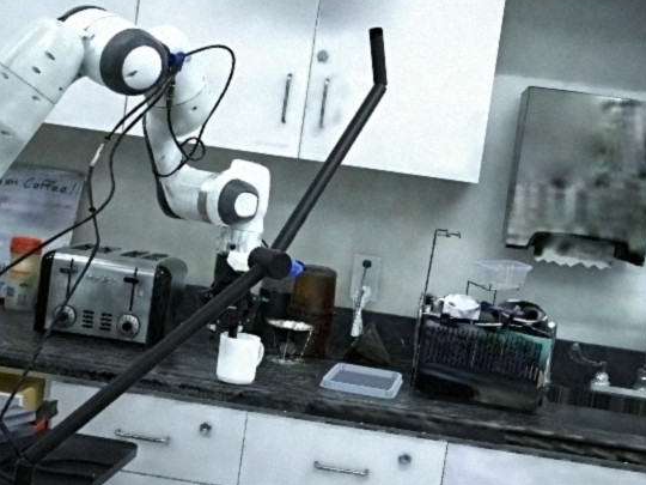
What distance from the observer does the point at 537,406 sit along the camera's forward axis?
214.9 cm

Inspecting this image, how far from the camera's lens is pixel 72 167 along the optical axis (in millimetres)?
2653

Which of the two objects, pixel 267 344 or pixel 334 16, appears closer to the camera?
pixel 334 16

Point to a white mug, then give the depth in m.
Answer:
(241, 355), 2.007 m

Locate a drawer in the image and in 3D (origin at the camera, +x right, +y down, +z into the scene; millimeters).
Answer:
[372, 471], at (98, 449, 2013)

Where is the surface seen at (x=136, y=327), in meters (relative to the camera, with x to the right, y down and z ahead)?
(-0.400, 0.183, 2.214)

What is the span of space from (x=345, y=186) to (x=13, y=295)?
848 mm

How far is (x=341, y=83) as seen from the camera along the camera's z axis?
2.246 metres

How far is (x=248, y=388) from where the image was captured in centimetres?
201.7

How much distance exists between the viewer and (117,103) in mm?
2295

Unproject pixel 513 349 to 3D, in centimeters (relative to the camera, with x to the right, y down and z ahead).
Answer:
(38.8, 21.7, 207.7)

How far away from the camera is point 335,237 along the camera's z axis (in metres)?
2.603

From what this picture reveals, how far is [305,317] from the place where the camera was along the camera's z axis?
2385 millimetres

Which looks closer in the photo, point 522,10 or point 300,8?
point 300,8

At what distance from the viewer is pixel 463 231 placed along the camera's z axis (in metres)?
2.573

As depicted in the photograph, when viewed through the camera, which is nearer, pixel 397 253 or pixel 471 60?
pixel 471 60

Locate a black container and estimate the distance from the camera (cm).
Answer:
[453,344], 209.0 cm

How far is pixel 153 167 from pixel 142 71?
0.356 m

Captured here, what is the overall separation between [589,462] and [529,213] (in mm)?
620

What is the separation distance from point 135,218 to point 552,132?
3.511 feet
